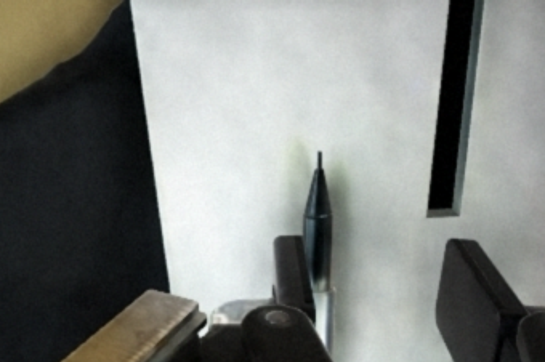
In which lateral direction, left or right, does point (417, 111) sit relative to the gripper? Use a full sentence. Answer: From the hand's current position, point (417, 111) is to the right.
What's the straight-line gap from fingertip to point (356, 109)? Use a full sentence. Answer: The gap between the jaw tips and point (356, 109) is about 38 mm.
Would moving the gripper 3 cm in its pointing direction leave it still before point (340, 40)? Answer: nope
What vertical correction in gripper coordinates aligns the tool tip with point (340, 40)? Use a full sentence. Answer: In the gripper frame, the vertical correction needed to align with point (340, 40) is 50 mm up.
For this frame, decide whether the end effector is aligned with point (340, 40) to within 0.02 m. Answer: nope
